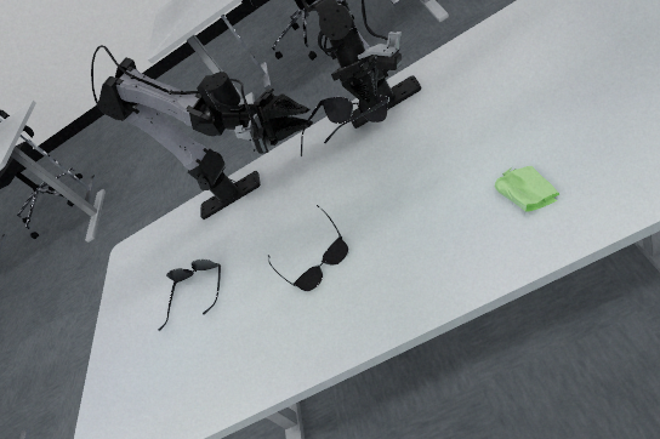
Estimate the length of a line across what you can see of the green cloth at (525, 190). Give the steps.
Actual size: about 7.4 cm
Endpoints: (514, 203), (540, 174)
Apparent size = sqrt((540 - 514)^2 + (203 - 174)^2) = 39 px
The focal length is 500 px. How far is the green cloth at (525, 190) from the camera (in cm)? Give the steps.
Depth = focal length * actual size / apparent size = 500 * 7.4 / 39 = 94.9 cm
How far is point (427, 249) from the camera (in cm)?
97.2
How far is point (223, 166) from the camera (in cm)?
135.6
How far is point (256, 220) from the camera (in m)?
1.306
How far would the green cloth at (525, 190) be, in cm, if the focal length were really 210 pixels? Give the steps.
Depth = focal length * actual size / apparent size = 210 * 7.4 / 39 = 39.8 cm
